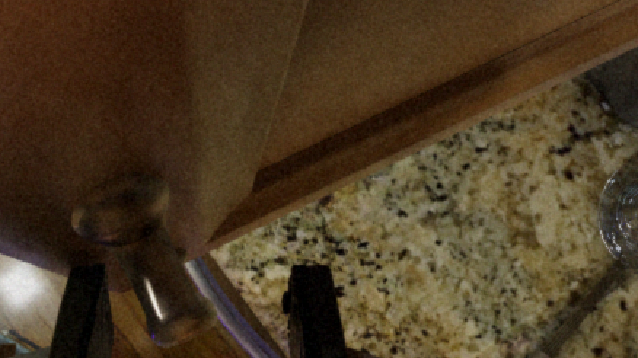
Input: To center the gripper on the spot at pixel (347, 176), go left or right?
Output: Right.
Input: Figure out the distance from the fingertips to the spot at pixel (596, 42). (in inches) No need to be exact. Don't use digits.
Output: Six inches.
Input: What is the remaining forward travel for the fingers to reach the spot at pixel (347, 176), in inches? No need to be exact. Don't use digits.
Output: Three inches.
